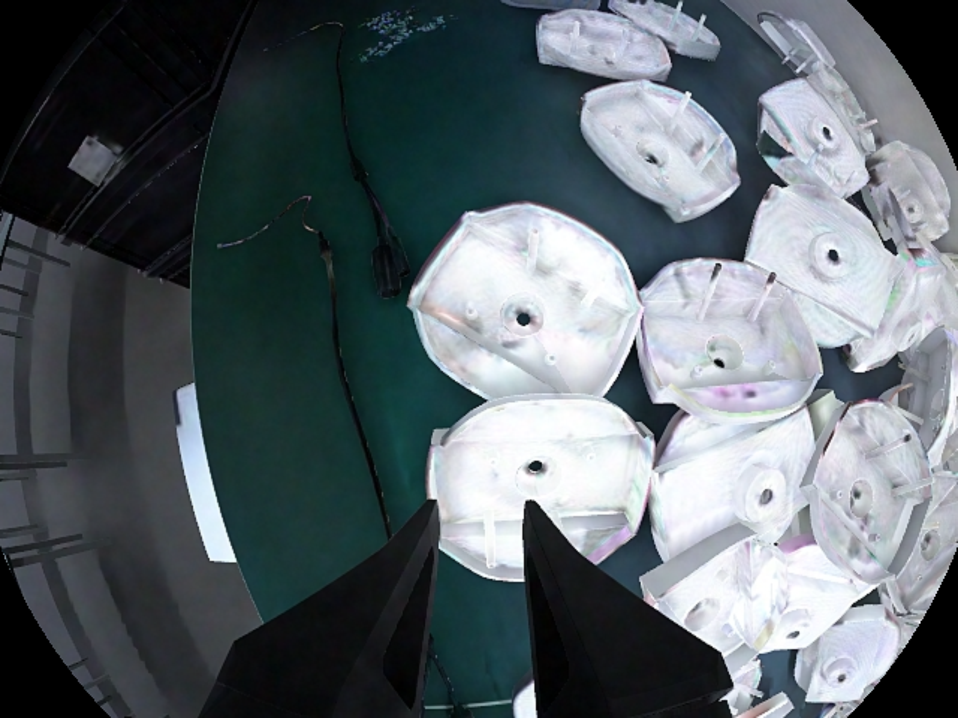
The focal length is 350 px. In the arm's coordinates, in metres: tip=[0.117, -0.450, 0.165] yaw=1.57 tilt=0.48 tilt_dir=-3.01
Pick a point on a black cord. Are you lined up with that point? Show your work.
Black cord: pixel (325, 250)
Going straight down, the gripper lands at: (492, 472)
Offset right in the picture: about -0.107 m
Offset up in the picture: about 0.131 m
Picture right, in the arm's axes = (cos(yaw), sin(yaw)) = (cos(1.57), sin(1.57)) = (0.001, 1.000)
Picture up, in the arm's axes = (-sin(yaw), cos(yaw)) = (-1.000, 0.001)
Move = offset right * picture right + offset up * picture up = -0.107 * (0.001, 1.000) + 0.131 * (-1.000, 0.001) = (-0.131, -0.107) m
New position = tip + move = (0.117, -0.450) + (-0.131, -0.107) = (-0.014, -0.557) m
Length of the move = sqrt((-0.131)^2 + (-0.107)^2) = 0.169 m
Lined up (within 0.02 m)? 0.169 >= 0.02, so no
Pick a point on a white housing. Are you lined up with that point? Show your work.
White housing: pixel (738, 314)
Going straight down, the gripper lands at: (492, 472)
Offset right in the picture: about 0.154 m
Offset up in the picture: about 0.085 m
Picture right, in the arm's axes = (cos(yaw), sin(yaw)) = (cos(1.57), sin(1.57)) = (0.001, 1.000)
Picture up, in the arm's axes = (-sin(yaw), cos(yaw)) = (-1.000, 0.001)
Move = offset right * picture right + offset up * picture up = 0.154 * (0.001, 1.000) + 0.085 * (-1.000, 0.001) = (-0.085, 0.154) m
New position = tip + move = (0.117, -0.450) + (-0.085, 0.154) = (0.032, -0.296) m
Length of the move = sqrt((-0.085)^2 + 0.154^2) = 0.176 m
Lined up (within 0.02 m)? 0.176 >= 0.02, so no
